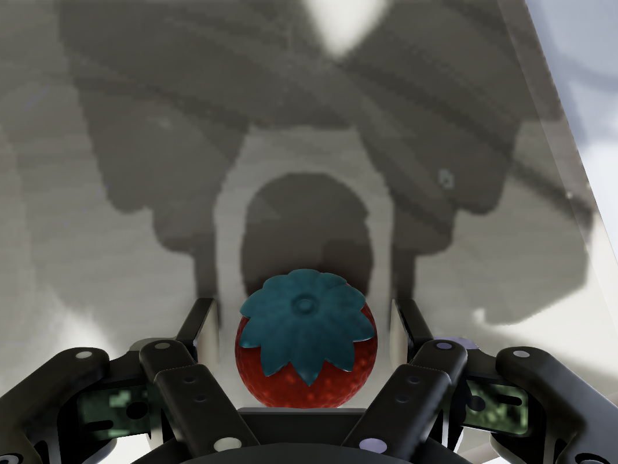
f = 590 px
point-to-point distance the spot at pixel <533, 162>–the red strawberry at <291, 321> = 3.7 inches
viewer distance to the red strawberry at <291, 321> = 6.6 inches
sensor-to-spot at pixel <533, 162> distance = 7.6 inches
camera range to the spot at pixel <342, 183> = 7.6 inches
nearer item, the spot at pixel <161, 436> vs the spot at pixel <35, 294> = The spot at pixel <161, 436>
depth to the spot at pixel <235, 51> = 7.3 inches
